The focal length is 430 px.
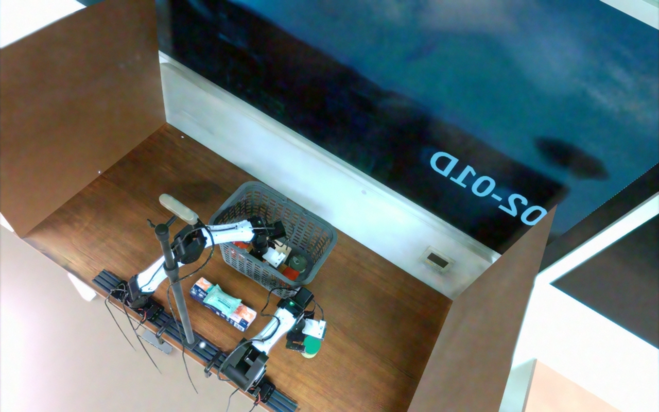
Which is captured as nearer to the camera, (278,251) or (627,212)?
(627,212)

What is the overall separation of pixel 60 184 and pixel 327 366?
1.27 metres

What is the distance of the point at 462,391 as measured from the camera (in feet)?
3.91

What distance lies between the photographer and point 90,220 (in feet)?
5.82

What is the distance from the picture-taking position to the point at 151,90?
189.9 cm

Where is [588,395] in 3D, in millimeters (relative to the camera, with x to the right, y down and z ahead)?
(1101, 807, 1832)

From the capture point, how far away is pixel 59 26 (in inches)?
51.37

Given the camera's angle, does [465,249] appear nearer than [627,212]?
No

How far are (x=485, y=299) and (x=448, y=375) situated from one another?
0.931 feet

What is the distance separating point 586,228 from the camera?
53.93 inches

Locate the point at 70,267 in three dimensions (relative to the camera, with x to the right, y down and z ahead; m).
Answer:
(-0.996, 0.235, 1.655)

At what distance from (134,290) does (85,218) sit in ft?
1.65

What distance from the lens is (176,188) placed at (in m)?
1.95

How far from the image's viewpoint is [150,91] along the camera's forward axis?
1894 millimetres

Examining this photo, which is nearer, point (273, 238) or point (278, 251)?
point (273, 238)

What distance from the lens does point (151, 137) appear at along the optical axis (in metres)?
2.07

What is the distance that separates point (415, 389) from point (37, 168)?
1.64m
